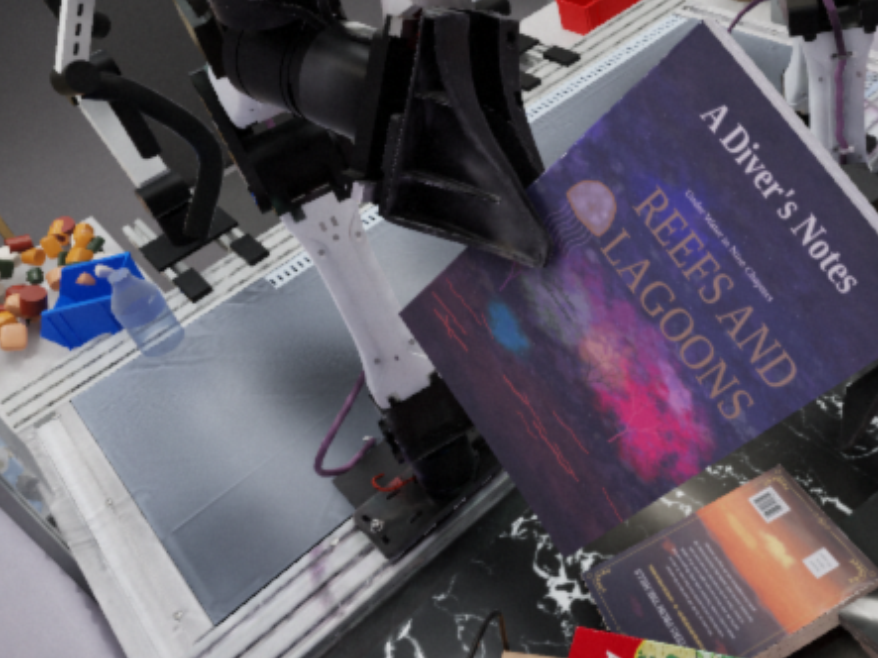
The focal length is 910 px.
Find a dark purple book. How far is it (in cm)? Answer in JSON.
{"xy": [672, 292], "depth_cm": 39.6}
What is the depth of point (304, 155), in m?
0.742
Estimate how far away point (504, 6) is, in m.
1.546
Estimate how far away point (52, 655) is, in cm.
68.0
